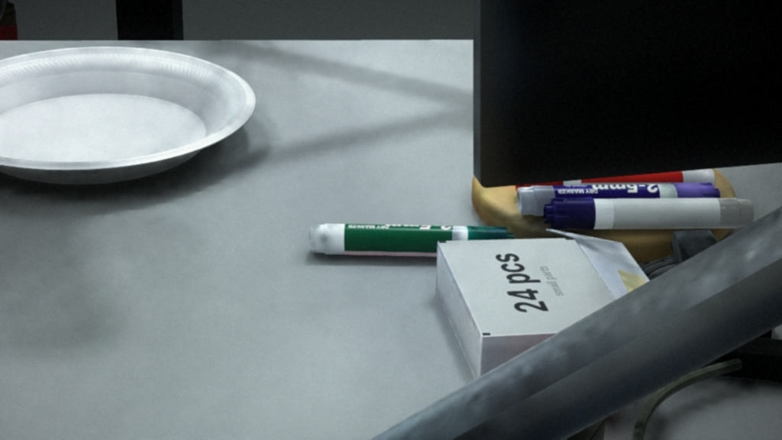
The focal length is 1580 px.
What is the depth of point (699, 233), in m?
0.929
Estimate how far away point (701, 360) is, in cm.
51.0
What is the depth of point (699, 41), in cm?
65.0
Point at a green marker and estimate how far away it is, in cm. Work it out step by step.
Pixel: (400, 236)
Edge pixels: (388, 224), (388, 255)
Size in the image = 255 - 224 = 31 px
Actual size ≈ 1.8 cm
Distance = focal length · actual size / size in the image = 1580 · 1.8 / 31 = 91.7 cm
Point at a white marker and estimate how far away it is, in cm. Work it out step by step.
Pixel: (674, 208)
Edge pixels: (595, 213), (753, 213)
Size in the image = 753 - 595 = 158 px
Actual size ≈ 9.6 cm
Distance = focal length · actual size / size in the image = 1580 · 9.6 / 158 = 96.0 cm
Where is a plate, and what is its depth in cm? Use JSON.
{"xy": [160, 113], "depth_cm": 114.3}
